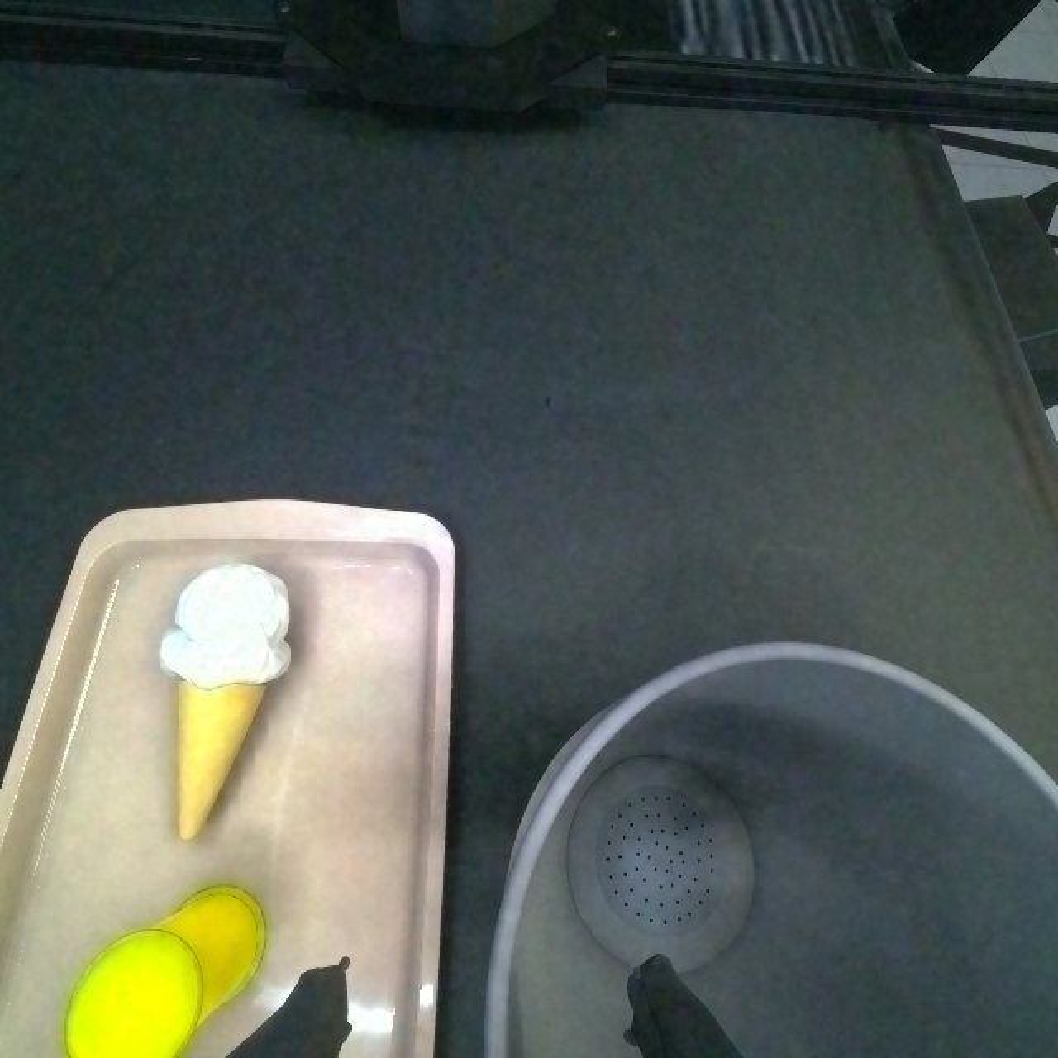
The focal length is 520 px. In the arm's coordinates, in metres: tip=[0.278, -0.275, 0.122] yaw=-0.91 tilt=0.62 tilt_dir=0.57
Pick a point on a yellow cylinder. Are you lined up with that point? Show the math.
Yellow cylinder: at (142, 1002)
Where the gripper would land, going straight down: (491, 846)
Error right in the image ≈ -0.086 m
Error up in the image ≈ -0.023 m
Image right, in the arm's axes = (cos(yaw), sin(yaw)) = (cos(-0.91), sin(-0.91)) = (0.614, -0.790)
Image up, in the arm's axes = (-sin(yaw), cos(yaw)) = (0.790, 0.614)
Move = error right × image right + error up × image up = -0.086 × (0.614, -0.790) + (-0.023) × (0.790, 0.614) = (-0.071, 0.054) m
Goal = tip + move = (0.278, -0.275) + (-0.071, 0.054) = (0.207, -0.221) m
Distance to move = √((-0.071)² + 0.054²) = 0.089 m
Lined up (within 0.02 m)? 0.089 ≥ 0.02, so no
